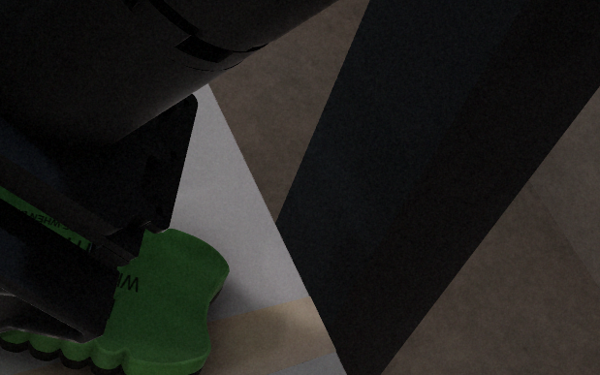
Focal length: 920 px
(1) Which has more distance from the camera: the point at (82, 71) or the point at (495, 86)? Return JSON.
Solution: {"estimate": "point at (495, 86)"}
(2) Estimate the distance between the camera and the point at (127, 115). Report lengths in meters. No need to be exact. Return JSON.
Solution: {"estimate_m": 0.21}
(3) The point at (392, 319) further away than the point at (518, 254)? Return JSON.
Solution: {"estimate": false}
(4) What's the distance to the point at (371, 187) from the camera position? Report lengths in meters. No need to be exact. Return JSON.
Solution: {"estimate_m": 0.82}
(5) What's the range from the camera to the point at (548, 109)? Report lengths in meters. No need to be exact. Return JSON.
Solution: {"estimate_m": 0.74}
